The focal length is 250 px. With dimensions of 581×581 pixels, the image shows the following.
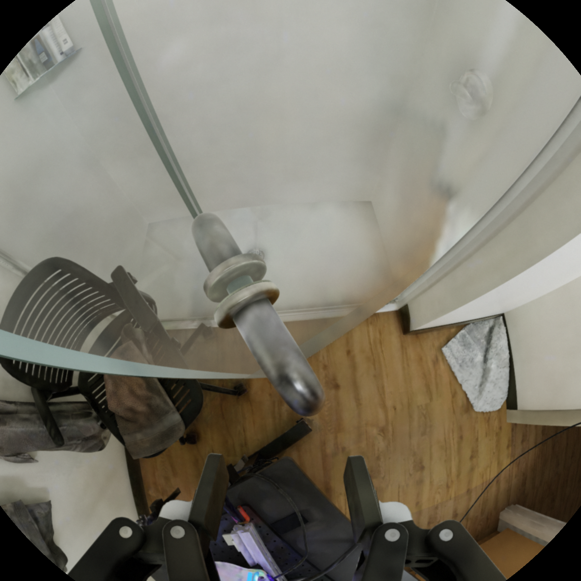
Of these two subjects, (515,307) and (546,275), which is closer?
(546,275)

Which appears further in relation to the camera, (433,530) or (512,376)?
(512,376)

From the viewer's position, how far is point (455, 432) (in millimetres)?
1028

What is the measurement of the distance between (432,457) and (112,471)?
165.9 cm

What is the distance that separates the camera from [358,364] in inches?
46.73

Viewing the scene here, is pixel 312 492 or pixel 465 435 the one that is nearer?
pixel 312 492

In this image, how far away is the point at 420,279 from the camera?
3.354 ft

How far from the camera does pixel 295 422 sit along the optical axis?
1096 mm

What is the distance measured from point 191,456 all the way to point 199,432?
15.6cm

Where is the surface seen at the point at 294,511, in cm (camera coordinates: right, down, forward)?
(0.9, 45.4, 37.0)

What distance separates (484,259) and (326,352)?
84.5 centimetres

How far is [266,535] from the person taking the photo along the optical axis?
0.338 m

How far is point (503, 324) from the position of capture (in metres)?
1.138

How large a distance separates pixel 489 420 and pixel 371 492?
5.523 feet

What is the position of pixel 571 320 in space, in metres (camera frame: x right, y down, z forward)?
(1.342, 0.142, 0.632)

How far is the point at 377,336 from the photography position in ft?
4.045

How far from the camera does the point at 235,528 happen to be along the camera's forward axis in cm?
33.1
